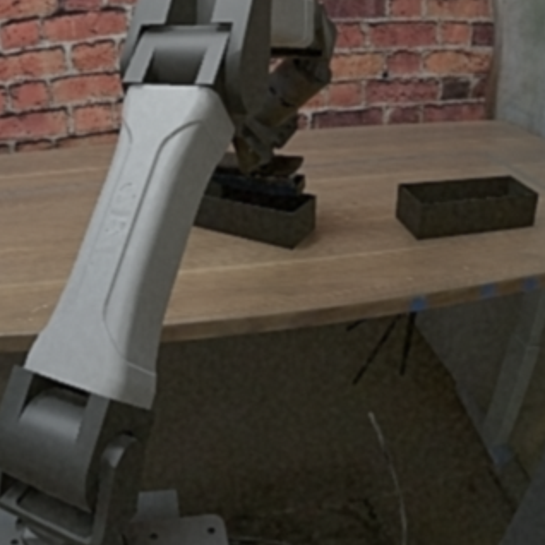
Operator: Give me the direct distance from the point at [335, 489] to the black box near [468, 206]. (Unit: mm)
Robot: 954
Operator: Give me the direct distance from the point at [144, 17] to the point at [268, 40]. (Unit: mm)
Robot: 90
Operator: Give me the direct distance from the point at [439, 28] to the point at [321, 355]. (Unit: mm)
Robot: 1147
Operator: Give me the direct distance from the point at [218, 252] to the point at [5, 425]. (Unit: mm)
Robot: 494
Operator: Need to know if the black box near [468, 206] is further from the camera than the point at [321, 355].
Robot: No
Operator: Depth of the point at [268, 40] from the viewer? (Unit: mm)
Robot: 381
